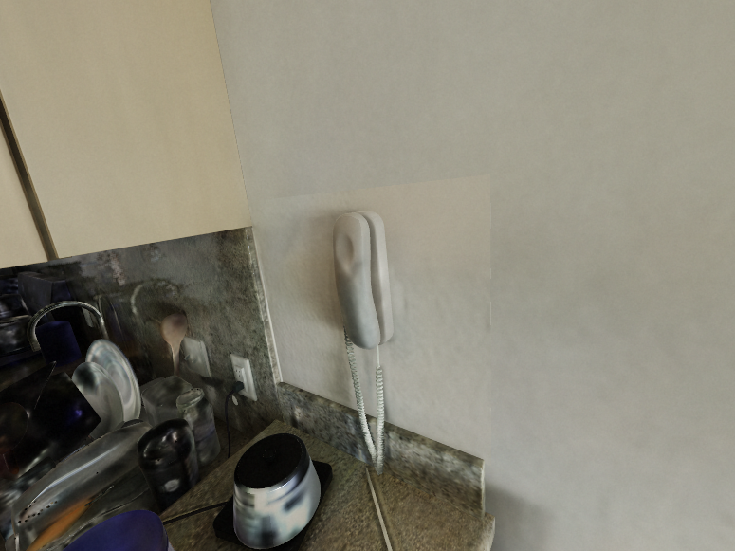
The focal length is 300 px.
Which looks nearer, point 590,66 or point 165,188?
point 590,66

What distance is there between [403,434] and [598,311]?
0.362 metres

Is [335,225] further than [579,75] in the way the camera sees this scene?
Yes

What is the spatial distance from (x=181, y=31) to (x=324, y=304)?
0.519m

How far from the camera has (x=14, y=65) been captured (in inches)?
13.72

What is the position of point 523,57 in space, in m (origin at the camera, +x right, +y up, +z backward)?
(0.162, 0.227, -0.304)

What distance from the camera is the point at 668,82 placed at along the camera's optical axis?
25.5 cm

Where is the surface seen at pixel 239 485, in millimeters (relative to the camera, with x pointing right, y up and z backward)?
(-191, -312, -465)

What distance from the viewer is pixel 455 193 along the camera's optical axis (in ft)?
1.248

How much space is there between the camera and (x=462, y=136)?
1.171ft

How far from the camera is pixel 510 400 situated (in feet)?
1.375

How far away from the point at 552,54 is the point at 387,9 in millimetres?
206

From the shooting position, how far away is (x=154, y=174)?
47.4cm

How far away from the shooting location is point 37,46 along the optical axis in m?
0.361

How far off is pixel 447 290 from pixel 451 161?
0.564 feet

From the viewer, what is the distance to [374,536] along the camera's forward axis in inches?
18.90

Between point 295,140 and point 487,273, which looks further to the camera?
point 295,140
